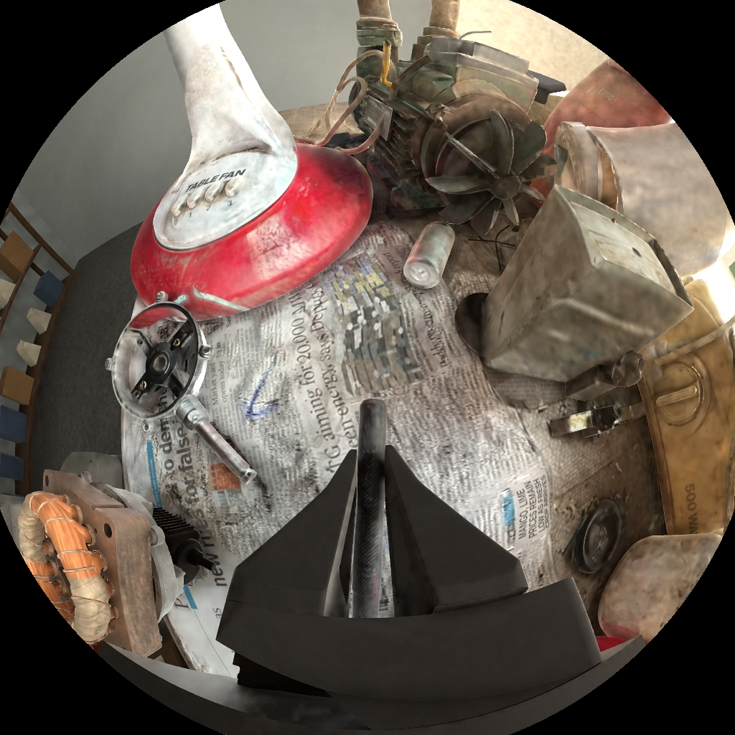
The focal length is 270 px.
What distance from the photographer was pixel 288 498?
5.39 inches

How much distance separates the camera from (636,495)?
0.12 m

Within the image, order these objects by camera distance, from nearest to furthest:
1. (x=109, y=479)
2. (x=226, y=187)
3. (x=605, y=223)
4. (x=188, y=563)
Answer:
(x=605, y=223)
(x=188, y=563)
(x=226, y=187)
(x=109, y=479)

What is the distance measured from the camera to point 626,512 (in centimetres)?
12.0

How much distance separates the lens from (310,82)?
35.69 inches

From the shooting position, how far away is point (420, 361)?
167 mm

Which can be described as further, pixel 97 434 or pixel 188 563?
pixel 97 434

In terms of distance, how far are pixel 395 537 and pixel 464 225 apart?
0.25 m

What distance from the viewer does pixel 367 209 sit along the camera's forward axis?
0.628 feet

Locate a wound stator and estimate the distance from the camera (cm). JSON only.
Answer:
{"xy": [125, 549], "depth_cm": 5.5}

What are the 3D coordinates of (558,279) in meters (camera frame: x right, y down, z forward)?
(0.080, -0.037, 0.089)

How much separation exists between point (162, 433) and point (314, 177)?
0.22 m

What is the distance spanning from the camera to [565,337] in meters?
0.11

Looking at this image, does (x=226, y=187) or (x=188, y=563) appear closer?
(x=188, y=563)

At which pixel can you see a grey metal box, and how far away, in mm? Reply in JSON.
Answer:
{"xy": [596, 298], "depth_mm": 80}

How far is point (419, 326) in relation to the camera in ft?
0.58

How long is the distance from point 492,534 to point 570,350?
11.4 cm

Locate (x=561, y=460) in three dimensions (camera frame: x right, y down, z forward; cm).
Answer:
(12.9, 6.2, 14.1)

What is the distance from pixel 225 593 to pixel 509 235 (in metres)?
0.35
